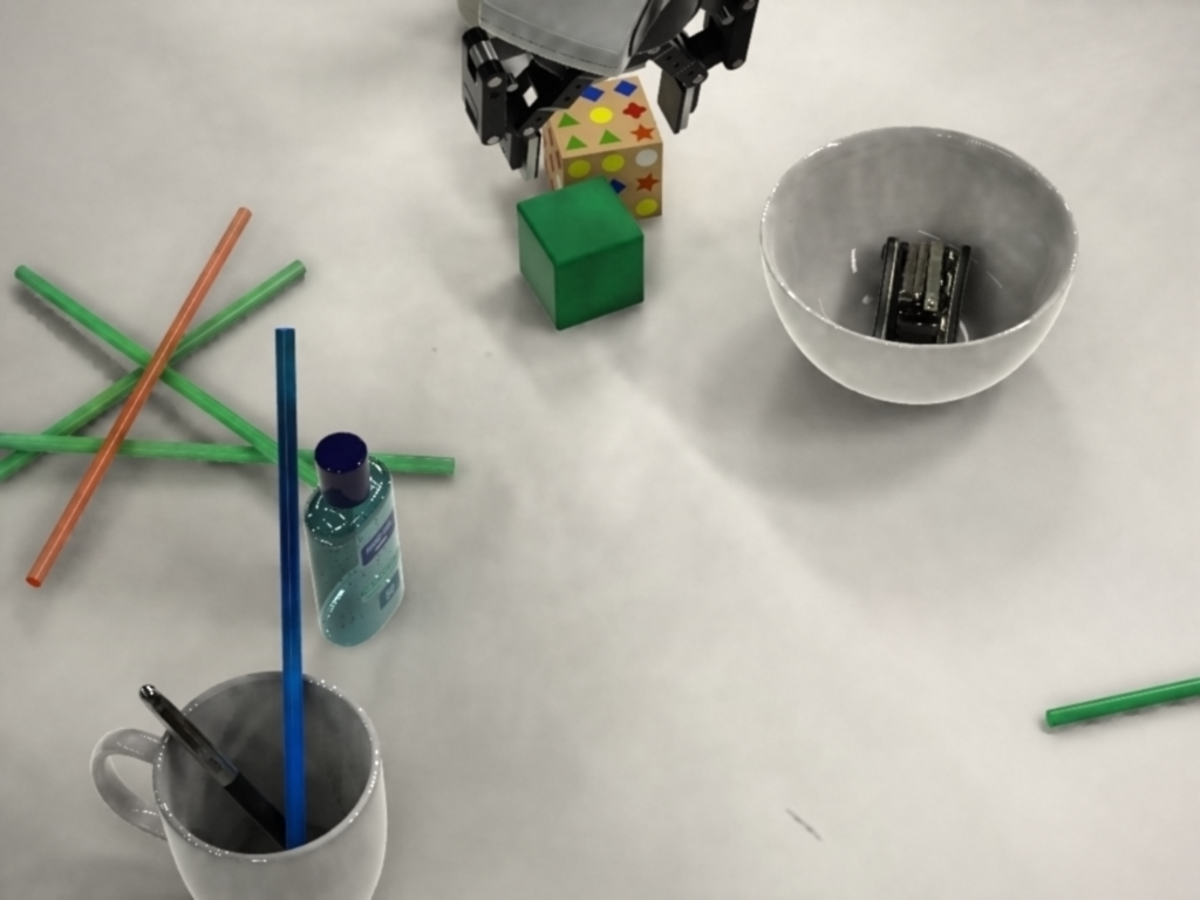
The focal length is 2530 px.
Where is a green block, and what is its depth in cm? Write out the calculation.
Location: (581, 257)
Endpoints: (560, 188), (603, 316)
Apparent span = sqrt((603 - 560)^2 + (316 - 188)^2) = 135 px
Physical span: about 6.9 cm
Distance = focal length * physical span / apparent span = 2530 * 6.9 / 135 = 129.3 cm
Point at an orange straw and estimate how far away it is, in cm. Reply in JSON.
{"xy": [185, 320], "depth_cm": 127.0}
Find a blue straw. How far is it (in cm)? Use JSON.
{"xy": [298, 789], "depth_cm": 103.6}
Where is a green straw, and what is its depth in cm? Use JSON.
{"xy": [209, 450], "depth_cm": 123.0}
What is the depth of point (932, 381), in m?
1.20
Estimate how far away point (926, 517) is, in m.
1.21
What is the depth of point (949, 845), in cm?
109.5
